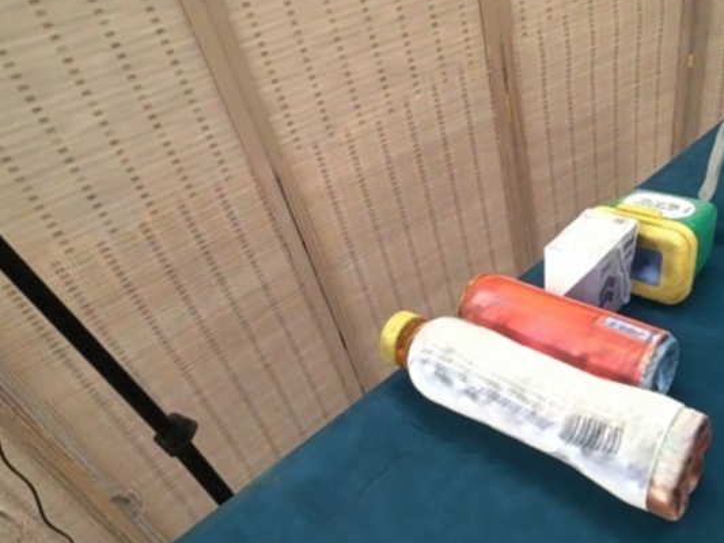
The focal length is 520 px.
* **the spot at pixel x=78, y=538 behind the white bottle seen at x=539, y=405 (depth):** 68 centimetres
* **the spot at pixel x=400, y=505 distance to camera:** 33 centimetres
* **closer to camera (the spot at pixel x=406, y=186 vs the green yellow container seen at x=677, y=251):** the green yellow container seen at x=677, y=251
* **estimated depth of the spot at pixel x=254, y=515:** 36 centimetres
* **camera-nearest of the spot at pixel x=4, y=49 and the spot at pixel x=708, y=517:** the spot at pixel x=708, y=517
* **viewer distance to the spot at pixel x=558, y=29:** 102 centimetres
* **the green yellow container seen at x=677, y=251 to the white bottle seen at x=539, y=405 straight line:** 17 centimetres
